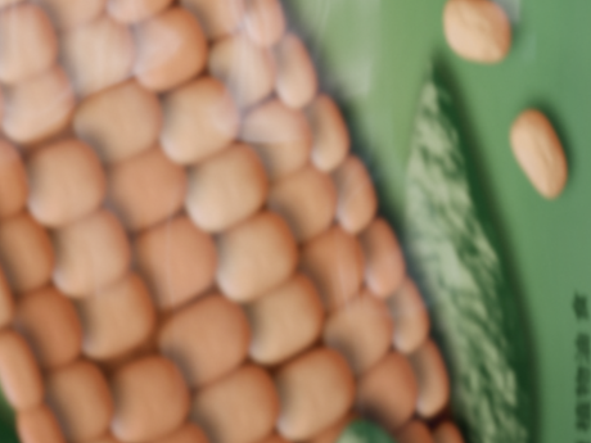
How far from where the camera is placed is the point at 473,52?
126 mm

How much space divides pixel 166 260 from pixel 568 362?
0.038 meters

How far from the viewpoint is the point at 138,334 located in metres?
0.113

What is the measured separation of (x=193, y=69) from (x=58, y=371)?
0.028 metres

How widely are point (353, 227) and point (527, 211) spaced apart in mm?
16

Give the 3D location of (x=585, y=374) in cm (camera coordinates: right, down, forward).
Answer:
(2.6, 1.4, 12.7)

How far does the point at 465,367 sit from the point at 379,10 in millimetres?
32

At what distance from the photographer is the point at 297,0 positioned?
12.3 centimetres

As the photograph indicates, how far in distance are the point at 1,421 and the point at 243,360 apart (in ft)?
0.067

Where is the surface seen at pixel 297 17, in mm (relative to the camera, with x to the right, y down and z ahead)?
(0, -18, 122)

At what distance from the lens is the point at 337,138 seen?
11.8cm

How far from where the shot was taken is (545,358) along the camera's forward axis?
0.403 feet

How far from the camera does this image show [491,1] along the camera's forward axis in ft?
0.420

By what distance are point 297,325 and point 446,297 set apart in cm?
1.3

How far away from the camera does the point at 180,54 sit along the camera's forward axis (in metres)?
0.119

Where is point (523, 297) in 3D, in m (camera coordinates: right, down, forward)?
(0.020, 0.006, 0.122)

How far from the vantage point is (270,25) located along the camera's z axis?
0.401 feet

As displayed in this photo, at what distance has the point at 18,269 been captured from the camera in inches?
4.44
